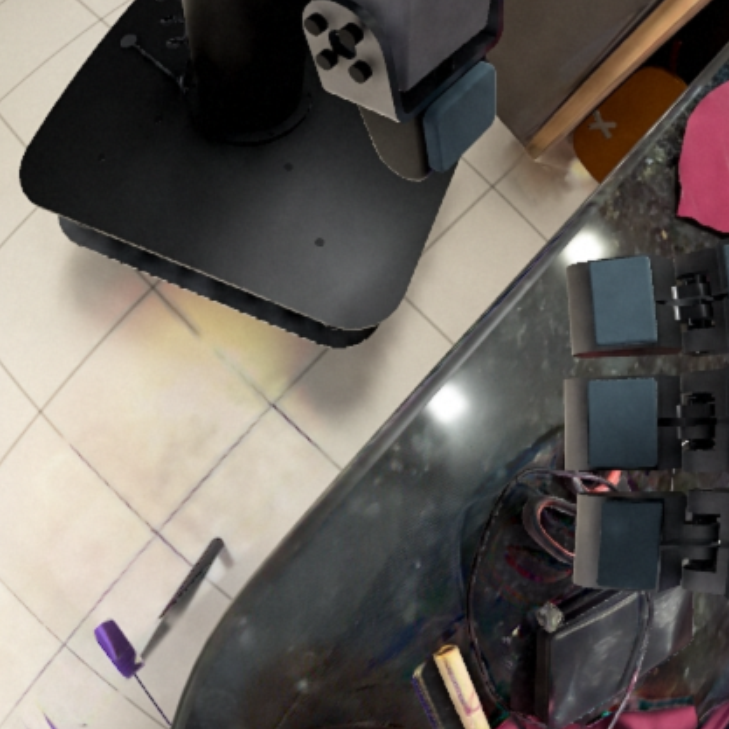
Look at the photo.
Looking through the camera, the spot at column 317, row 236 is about 0.727 m away.
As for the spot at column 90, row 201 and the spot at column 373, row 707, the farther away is the spot at column 90, row 201.
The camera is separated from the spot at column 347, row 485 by 0.260 m.
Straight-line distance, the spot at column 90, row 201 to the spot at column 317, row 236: 0.338 m.
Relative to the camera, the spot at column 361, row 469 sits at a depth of 0.262 m.
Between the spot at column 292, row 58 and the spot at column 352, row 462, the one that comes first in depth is the spot at column 352, row 462.
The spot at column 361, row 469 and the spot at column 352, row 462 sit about 0.008 m from each other.
